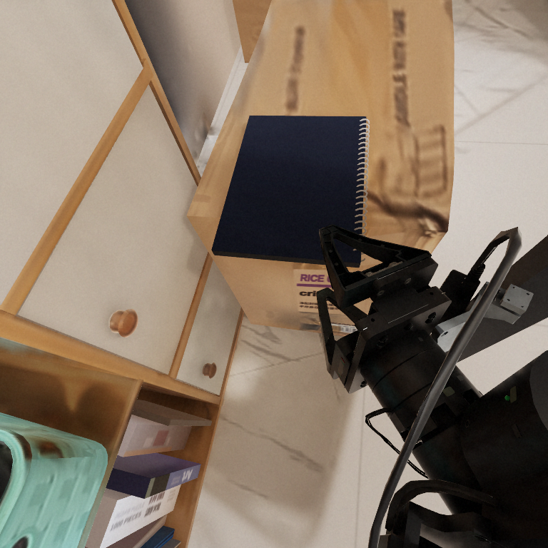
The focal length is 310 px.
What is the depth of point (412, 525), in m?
0.152
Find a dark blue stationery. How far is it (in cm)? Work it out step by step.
Location: (327, 158)
Endpoints: (229, 186), (366, 191)
Size in the image = √((366 − 229)² + (191 − 186)²) = 137 px
True size ≈ 15.7 cm
Depth = focal length × true size / size in the image = 310 × 15.7 / 137 = 35.5 cm
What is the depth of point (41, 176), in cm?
19.9
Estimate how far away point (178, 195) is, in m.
0.370
